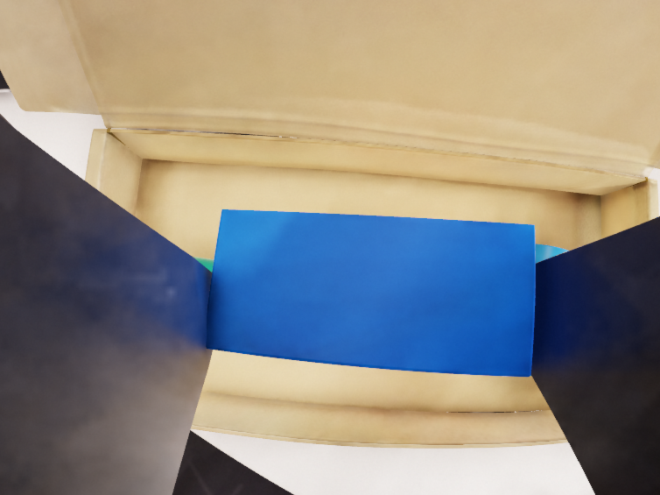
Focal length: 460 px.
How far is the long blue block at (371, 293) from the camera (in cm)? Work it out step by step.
True size: about 2.6 cm
Endpoints: (367, 367), (376, 215)
Size in pixels = sqrt((376 - 367)^2 + (367 - 215)^2) = 152 px
Depth = focal length * true size / size in pixels = 460 * 2.6 / 152 = 7.9 cm
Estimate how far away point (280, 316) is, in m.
0.08
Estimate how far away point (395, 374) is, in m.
0.21
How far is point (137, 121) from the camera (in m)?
0.18
